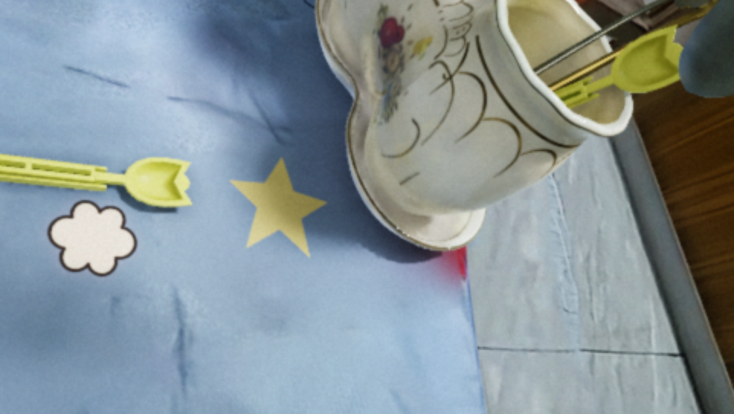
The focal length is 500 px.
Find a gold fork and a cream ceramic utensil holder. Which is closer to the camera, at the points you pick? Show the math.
Gold fork: at (583, 71), depth ≈ 23.8 cm
Cream ceramic utensil holder: at (458, 115), depth ≈ 21.6 cm
Compare the depths: 21.6 < 23.8
Closer: cream ceramic utensil holder
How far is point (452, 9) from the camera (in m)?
0.23
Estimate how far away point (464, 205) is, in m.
0.25
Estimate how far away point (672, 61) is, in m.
0.22
